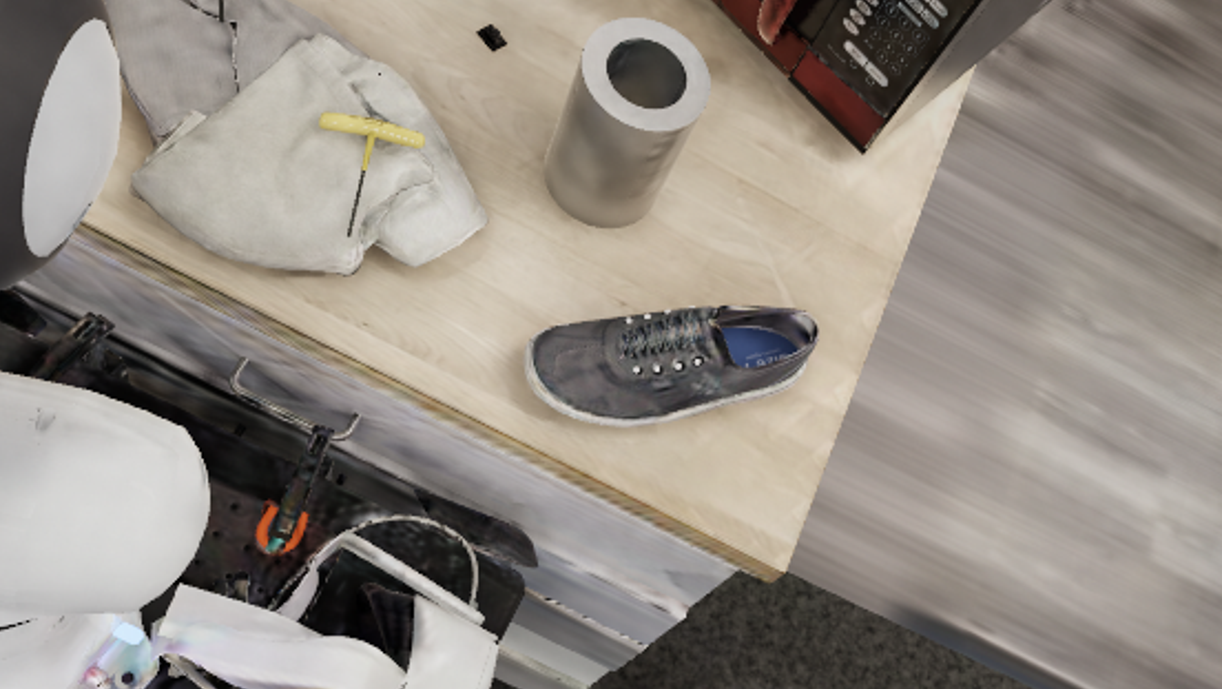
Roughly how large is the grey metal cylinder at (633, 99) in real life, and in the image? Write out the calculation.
Physical size ≈ 18.1 cm
Edges: (573, 219), (670, 27)
Apparent size = √((670 - 573)² + (219 - 27)²) = 215 px
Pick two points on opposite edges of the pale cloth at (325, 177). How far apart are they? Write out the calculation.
Physical size ≈ 21.3 cm
Edges: (213, 252), (429, 108)
Apparent size = √((429 - 213)² + (252 - 108)²) = 260 px
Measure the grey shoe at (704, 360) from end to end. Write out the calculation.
Physical size ≈ 24.3 cm
Edges: (529, 385), (814, 346)
Apparent size = √((814 - 529)² + (385 - 346)²) = 288 px
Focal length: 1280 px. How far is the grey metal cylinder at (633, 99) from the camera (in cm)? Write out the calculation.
Depth = focal length × physical size / apparent size = 1280 × 18.1 / 215 = 107.8 cm
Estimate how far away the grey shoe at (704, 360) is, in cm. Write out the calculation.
Depth = focal length × physical size / apparent size = 1280 × 24.3 / 288 = 108.0 cm
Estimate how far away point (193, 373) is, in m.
1.12
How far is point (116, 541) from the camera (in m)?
0.59
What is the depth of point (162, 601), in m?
0.92
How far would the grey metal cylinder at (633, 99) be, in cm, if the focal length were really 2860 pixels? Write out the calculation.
Depth = focal length × physical size / apparent size = 2860 × 18.1 / 215 = 240.8 cm
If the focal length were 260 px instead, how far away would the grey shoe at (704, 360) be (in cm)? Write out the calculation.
Depth = focal length × physical size / apparent size = 260 × 24.3 / 288 = 21.9 cm
